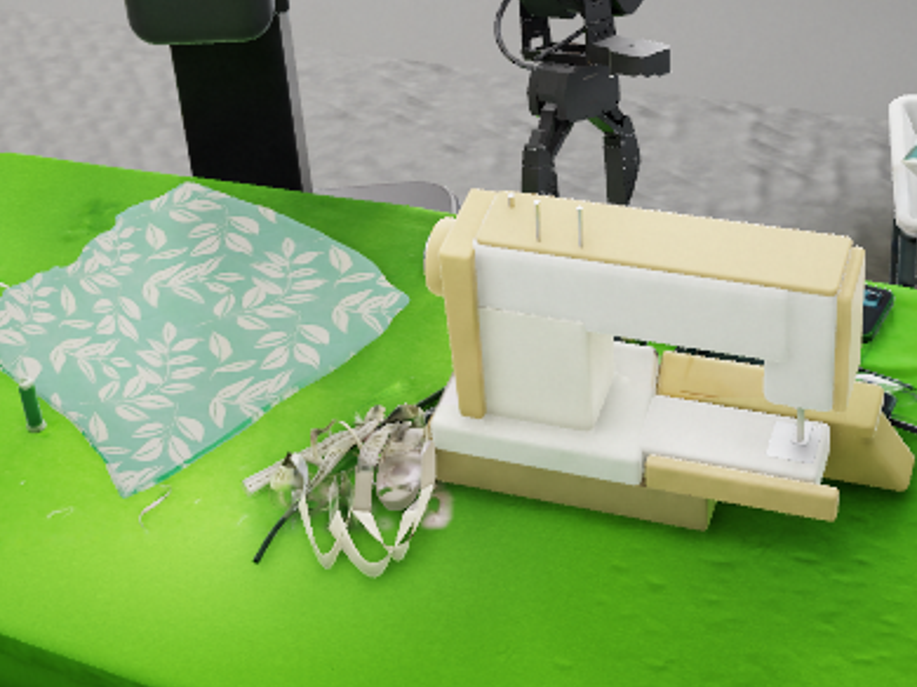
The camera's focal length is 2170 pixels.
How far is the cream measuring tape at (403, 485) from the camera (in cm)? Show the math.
Physical size ≈ 15.6 cm
Edges: (306, 531), (431, 440)
Size in the image = √((431 − 306)² + (531 − 440)²) = 155 px
Depth = focal length × physical size / size in the image = 2170 × 15.6 / 155 = 218.4 cm
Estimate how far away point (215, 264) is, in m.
2.53
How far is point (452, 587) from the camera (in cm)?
207.5
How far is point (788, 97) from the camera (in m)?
3.94
